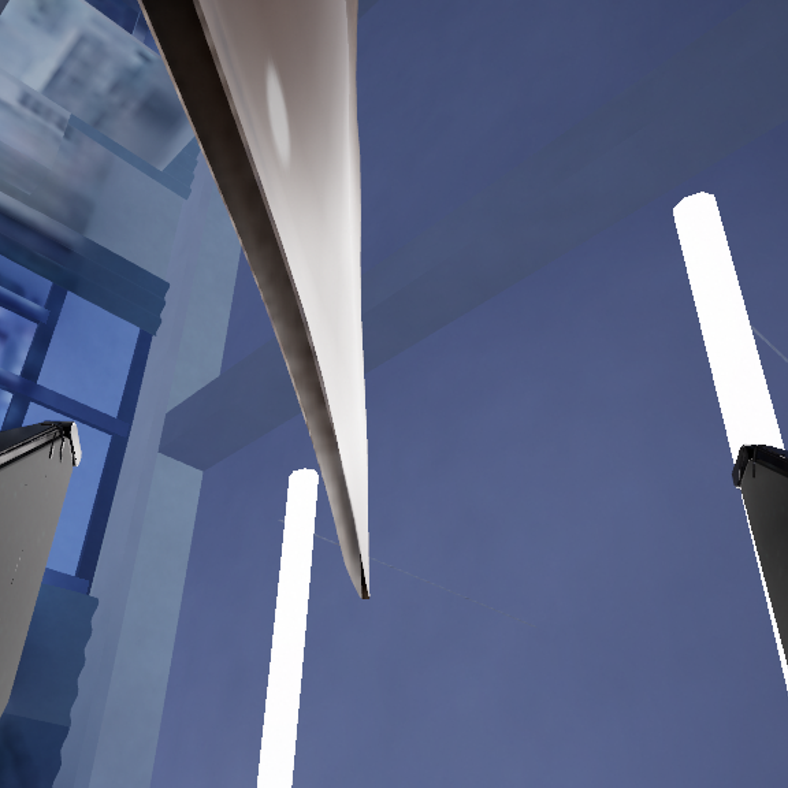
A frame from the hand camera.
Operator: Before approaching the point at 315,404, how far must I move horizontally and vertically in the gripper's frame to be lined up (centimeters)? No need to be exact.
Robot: Left: 2 cm / down: 6 cm.
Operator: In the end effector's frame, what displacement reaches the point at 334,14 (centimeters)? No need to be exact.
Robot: Left: 2 cm / up: 2 cm / forward: 18 cm.
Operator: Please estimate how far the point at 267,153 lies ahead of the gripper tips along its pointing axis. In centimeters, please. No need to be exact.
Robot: ~7 cm.
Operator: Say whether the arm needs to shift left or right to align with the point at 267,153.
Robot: Left.
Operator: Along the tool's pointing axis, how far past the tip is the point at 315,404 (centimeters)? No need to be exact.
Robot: ~11 cm.
